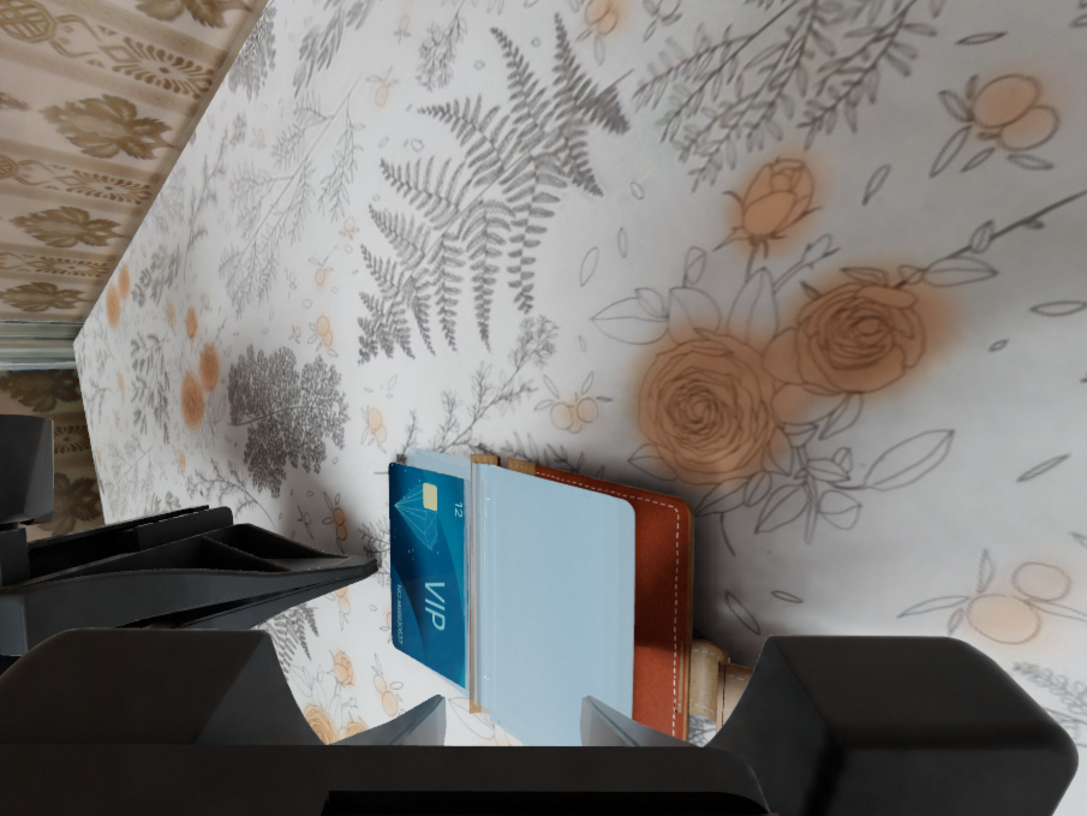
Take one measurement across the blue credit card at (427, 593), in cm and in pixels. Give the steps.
Actual size: about 8.5 cm
Edges: (425, 470), (429, 668)
Size in the image = sqrt((429 - 425)^2 + (668 - 470)^2) = 198 px
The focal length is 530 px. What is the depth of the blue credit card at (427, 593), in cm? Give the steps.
Depth = focal length * actual size / size in the image = 530 * 8.5 / 198 = 22.8 cm
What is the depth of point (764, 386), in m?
0.14
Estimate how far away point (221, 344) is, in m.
0.34
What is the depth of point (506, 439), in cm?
19.7
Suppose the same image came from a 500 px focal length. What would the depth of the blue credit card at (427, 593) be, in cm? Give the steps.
Depth = focal length * actual size / size in the image = 500 * 8.5 / 198 = 21.5 cm
